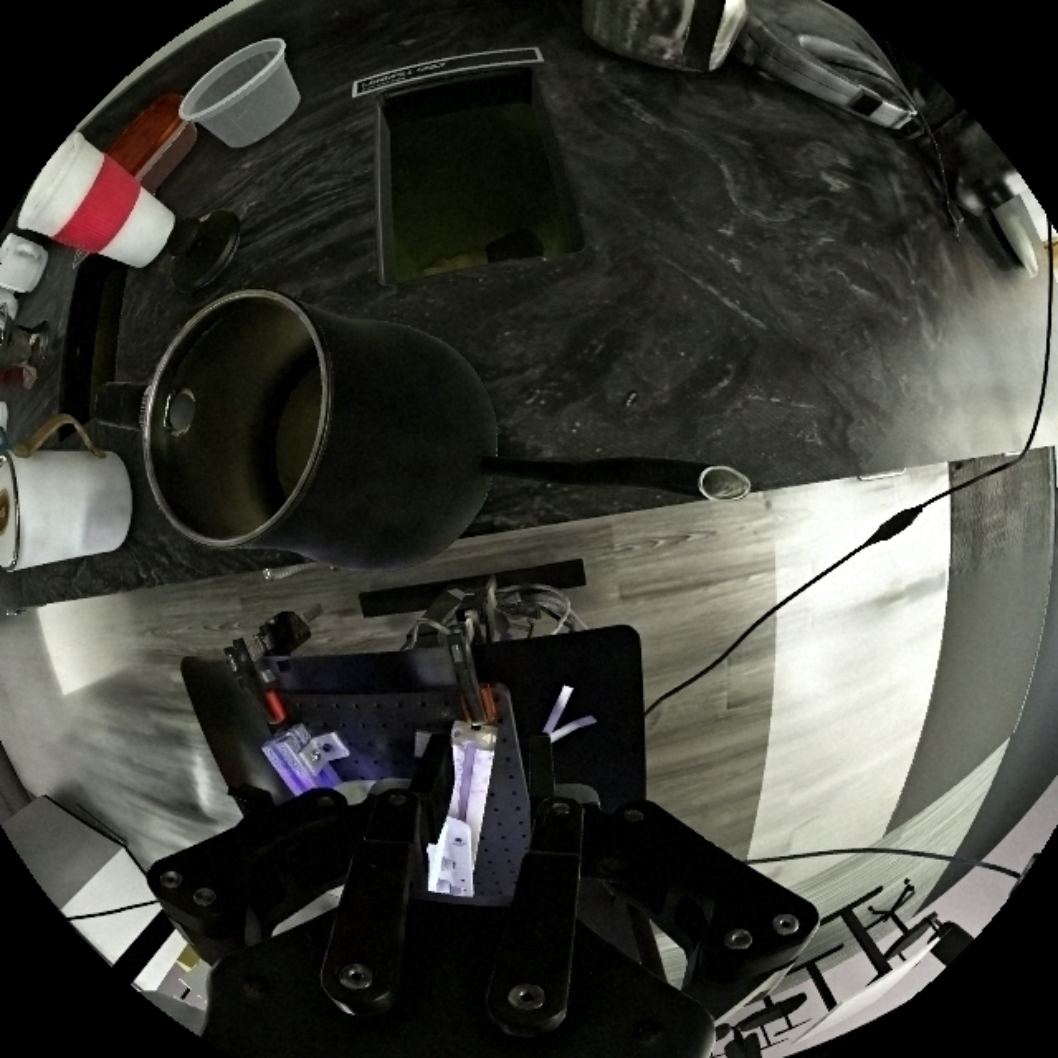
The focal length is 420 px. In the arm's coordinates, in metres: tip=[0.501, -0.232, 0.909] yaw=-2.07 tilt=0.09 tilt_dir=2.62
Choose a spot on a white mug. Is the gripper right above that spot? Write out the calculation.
White mug: pixel (90, 518)
Going straight down, the gripper lands at: (524, 520)
Error right in the picture ≈ -0.342 m
Error up in the picture ≈ 0.084 m
Picture right, in the arm's axes = (cos(yaw), sin(yaw)) = (cos(-2.07), sin(-2.07)) = (-0.479, -0.878)
Picture up, in the arm's axes = (-sin(yaw), cos(yaw)) = (0.878, -0.479)
Move = error right * picture right + error up * picture up = -0.342 * (-0.479, -0.878) + 0.084 * (0.878, -0.479) = (0.238, 0.260) m
Target = tip + move = (0.501, -0.232) + (0.238, 0.260) = (0.739, 0.028) m
Distance to move = sqrt(0.238^2 + 0.260^2) = 0.352 m
Lined up (within 0.02 m)? 0.352 >= 0.02, so no
